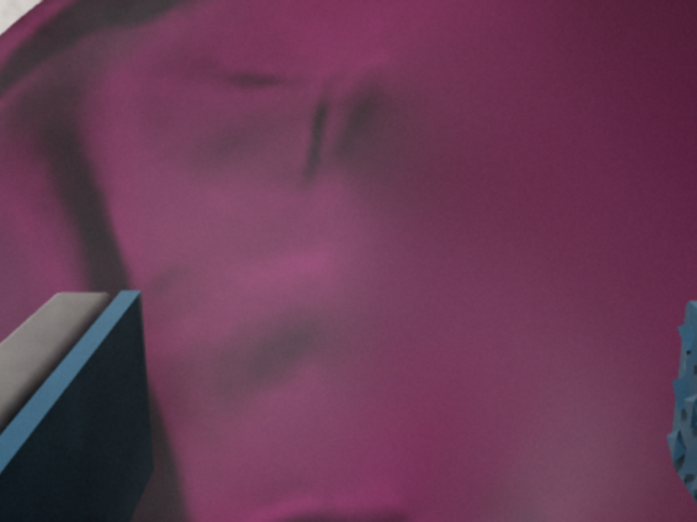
| distance camera to the surface at (310, 77) | 9.4 inches |
| the surface at (280, 2) camera depth | 9.7 inches |
| the surface at (445, 412) z-depth | 7.8 inches |
| measured depth of the surface at (253, 41) | 9.5 inches |
| depth to the surface at (183, 26) | 9.6 inches |
